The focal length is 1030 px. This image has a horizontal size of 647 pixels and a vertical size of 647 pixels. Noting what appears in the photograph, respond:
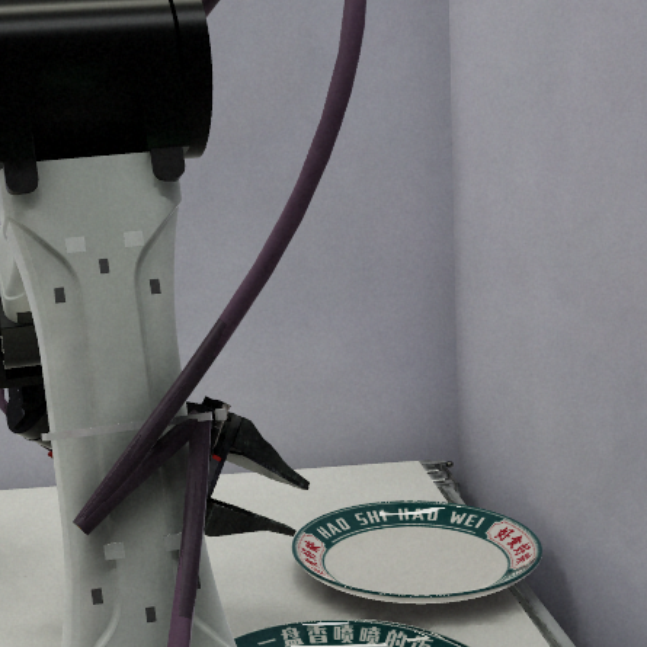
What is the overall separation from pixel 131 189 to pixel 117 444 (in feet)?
0.28

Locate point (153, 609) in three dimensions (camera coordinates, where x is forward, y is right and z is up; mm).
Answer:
(335, -57, -96)

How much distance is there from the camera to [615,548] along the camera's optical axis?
755 millimetres

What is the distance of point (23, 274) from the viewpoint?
0.35m

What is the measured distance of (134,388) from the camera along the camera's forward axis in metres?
0.34

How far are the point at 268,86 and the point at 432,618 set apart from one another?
569 mm

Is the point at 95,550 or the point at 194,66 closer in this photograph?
the point at 95,550

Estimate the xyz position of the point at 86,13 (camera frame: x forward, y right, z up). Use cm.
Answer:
(35.0, -8.2, 10.6)

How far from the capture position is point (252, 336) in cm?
112.7

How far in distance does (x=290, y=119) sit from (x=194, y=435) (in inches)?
31.18

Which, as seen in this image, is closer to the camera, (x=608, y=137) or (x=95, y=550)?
(x=95, y=550)

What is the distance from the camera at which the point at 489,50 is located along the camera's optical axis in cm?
97.2

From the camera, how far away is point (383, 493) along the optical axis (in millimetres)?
1063

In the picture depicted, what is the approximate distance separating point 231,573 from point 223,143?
455mm

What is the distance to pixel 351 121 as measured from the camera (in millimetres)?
1102

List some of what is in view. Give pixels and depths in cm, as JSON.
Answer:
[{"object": "white round plate", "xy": [477, 545], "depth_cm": 90.7}]

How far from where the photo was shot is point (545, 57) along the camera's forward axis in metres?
0.83

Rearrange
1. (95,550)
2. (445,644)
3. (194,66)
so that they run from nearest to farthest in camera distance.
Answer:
(95,550) → (194,66) → (445,644)
